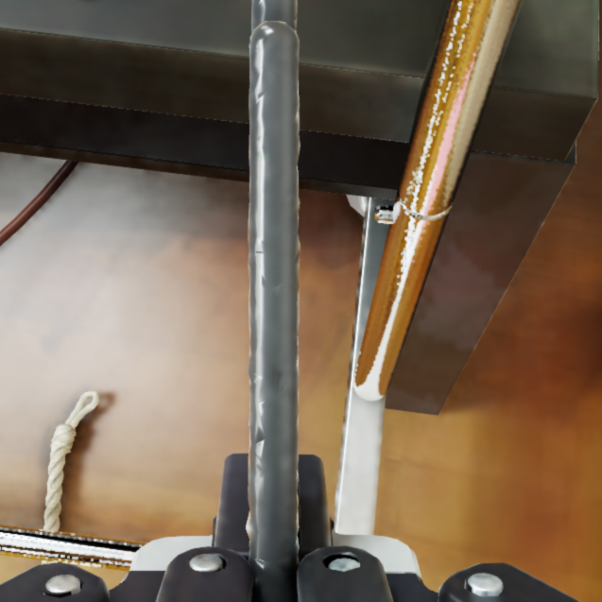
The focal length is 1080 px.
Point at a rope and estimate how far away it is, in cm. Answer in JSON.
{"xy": [60, 443], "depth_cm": 78.3}
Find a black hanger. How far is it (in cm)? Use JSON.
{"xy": [275, 322], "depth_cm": 14.6}
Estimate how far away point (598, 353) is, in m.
0.831
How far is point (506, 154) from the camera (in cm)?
44.6
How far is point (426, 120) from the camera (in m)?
0.380
